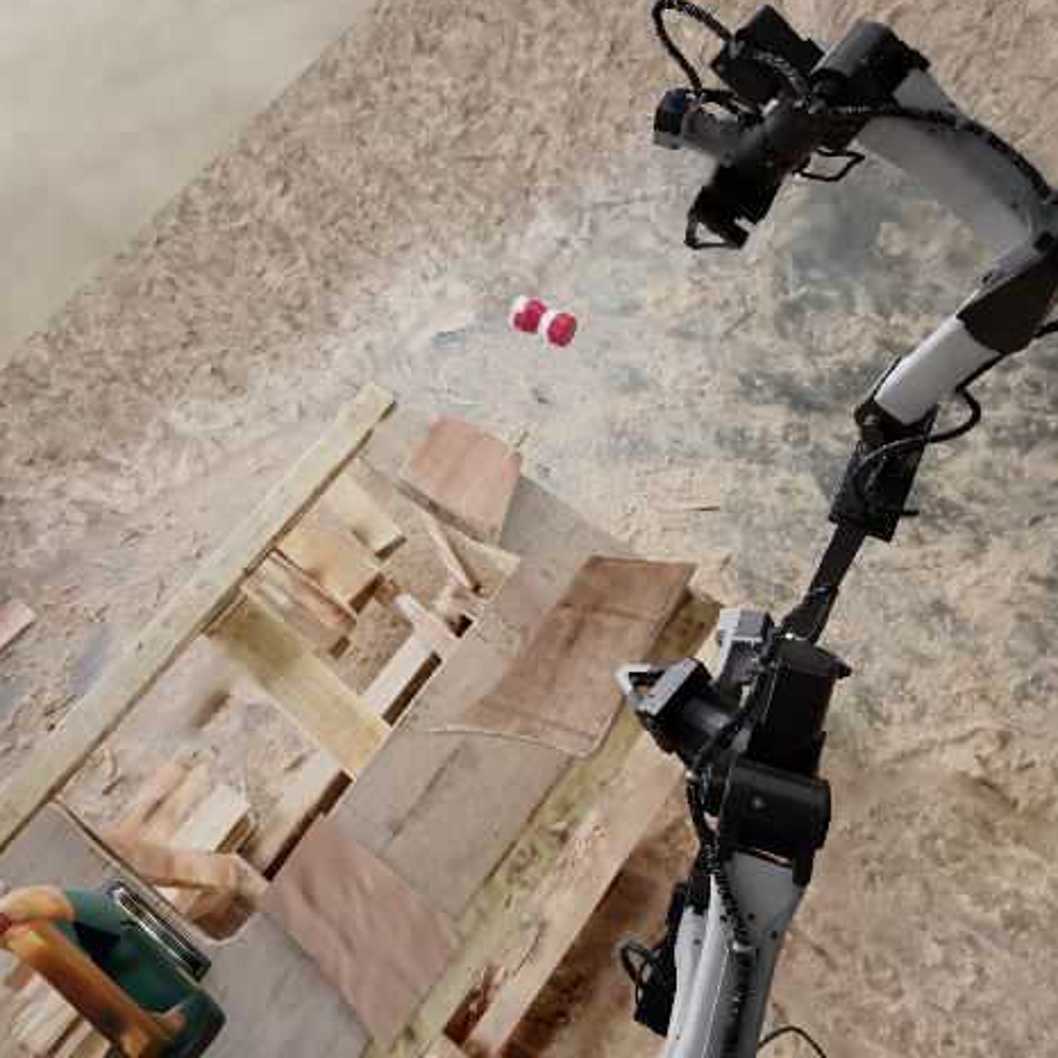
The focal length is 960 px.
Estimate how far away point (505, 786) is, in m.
1.05
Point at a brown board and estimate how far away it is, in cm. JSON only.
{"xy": [611, 600], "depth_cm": 95.6}
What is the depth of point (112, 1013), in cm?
79.9
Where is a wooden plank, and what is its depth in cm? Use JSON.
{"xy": [318, 561], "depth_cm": 193.1}
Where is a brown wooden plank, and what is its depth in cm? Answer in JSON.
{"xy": [400, 963], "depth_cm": 97.6}
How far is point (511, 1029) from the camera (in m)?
1.59
